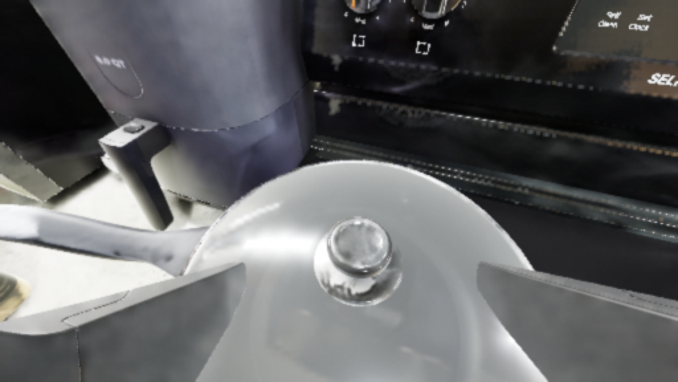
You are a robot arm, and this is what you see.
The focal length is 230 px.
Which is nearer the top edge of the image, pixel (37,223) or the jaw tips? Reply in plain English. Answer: Pixel (37,223) is nearer the top of the image than the jaw tips.
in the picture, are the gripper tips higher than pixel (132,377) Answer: Yes.
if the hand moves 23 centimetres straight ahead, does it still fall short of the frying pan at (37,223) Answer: no
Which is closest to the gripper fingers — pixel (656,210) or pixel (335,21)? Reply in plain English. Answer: Pixel (335,21) is nearest.
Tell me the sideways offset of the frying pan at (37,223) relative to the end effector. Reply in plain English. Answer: Estimate: 24.8 centimetres to the left.
